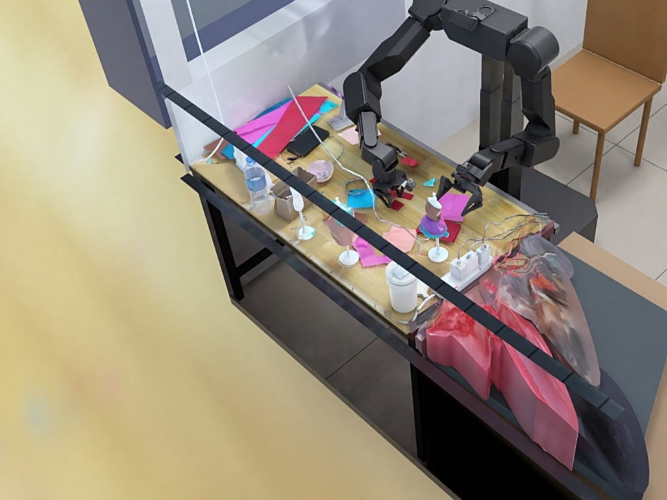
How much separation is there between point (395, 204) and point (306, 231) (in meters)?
0.310

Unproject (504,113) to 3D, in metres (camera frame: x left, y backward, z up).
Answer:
(-0.600, -3.196, 0.479)

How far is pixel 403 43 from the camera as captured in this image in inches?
117.71

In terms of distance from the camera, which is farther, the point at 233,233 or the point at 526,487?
the point at 233,233

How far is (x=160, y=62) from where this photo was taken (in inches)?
116.49

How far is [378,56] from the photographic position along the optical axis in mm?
3021

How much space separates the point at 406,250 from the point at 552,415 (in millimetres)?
791

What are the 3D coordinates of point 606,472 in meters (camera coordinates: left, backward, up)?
(-0.696, -2.323, -0.569)

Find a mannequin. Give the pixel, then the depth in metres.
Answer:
[436,254], 2.850 metres

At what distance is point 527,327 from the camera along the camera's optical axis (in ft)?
8.141

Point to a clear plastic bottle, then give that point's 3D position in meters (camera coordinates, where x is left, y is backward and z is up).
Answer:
(262, 205), at (0.237, -3.025, 0.148)

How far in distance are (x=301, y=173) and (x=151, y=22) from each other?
0.683 m

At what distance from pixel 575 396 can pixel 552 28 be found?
2548 millimetres

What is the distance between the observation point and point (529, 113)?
9.694ft

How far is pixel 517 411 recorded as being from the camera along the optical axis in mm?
2464

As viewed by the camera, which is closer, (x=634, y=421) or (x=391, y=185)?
(x=634, y=421)

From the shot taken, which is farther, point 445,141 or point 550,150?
point 445,141

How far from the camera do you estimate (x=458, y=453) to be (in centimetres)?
289.3

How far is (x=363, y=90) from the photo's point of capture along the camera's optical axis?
2963 millimetres
